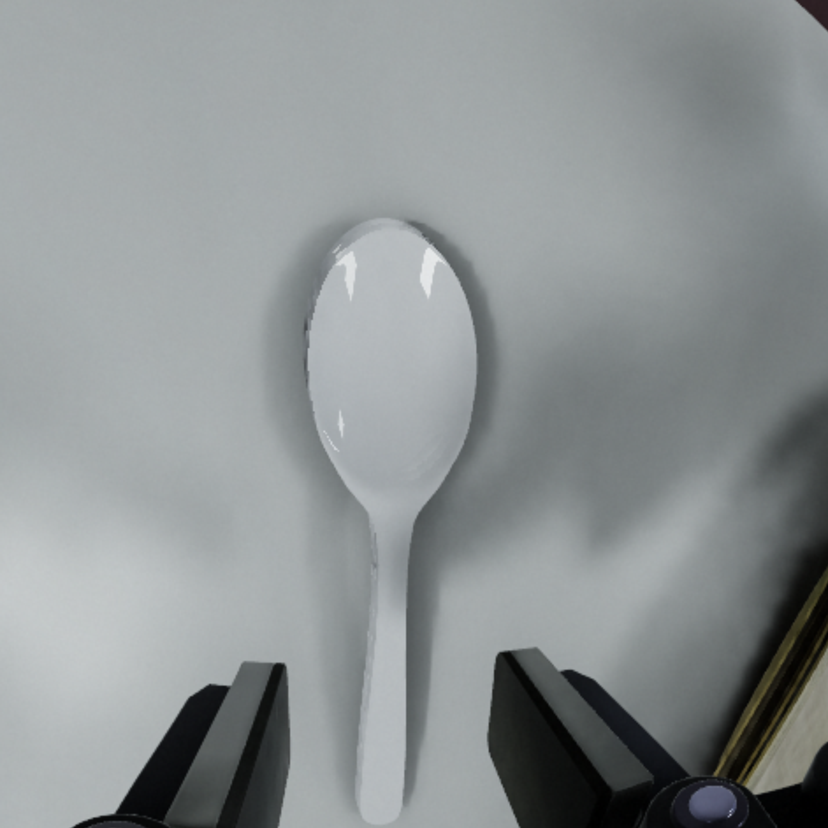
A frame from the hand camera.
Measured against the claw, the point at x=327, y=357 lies left.
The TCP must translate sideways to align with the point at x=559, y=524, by 5 cm to the right.
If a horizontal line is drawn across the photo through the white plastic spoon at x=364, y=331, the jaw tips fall below it.
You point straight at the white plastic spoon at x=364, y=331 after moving 0 cm to the left and 7 cm up.
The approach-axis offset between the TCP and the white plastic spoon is 4 cm.
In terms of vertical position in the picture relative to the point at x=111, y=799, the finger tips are further up.
